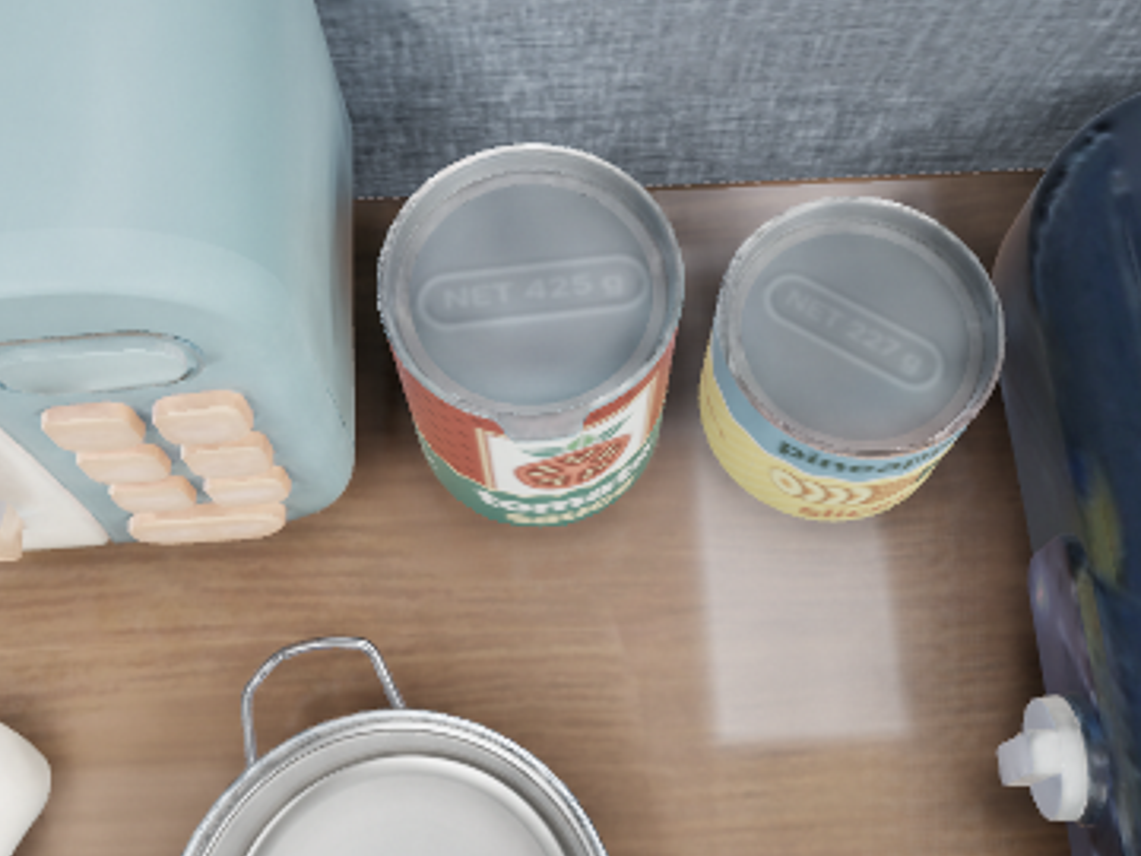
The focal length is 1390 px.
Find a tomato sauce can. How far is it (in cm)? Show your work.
Location: (515, 258)
Opposite edges: (409, 294), (652, 294)
Apparent span = 652 − 409 = 243 px
Physical span ≈ 5.3 cm
Depth = focal length × physical span / apparent span = 1390 × 5.3 / 243 = 30.3 cm
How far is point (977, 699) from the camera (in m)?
0.340
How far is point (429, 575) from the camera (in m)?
0.355
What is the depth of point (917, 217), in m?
0.332
